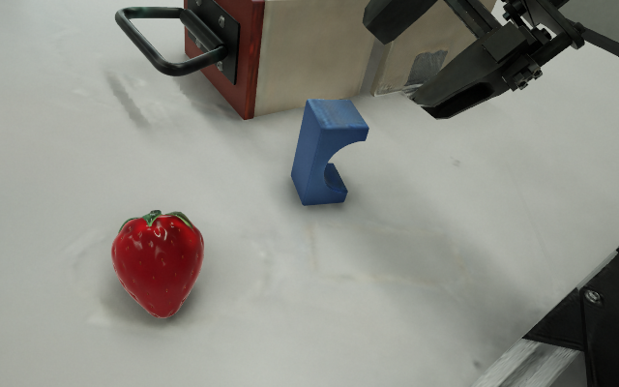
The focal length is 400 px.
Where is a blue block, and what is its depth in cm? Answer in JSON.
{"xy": [329, 116], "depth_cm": 22.4}
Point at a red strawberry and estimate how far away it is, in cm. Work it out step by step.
Pixel: (160, 268)
Opposite edges: (131, 296), (185, 214)
Span in the image = √((185 - 131)² + (296 - 214)²) = 98 px
Actual span ≈ 4.1 cm
Depth = focal length · actual span / span in the image = 400 · 4.1 / 98 = 16.7 cm
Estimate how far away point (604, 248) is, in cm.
28.3
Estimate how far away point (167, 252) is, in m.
0.169
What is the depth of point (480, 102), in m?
0.196
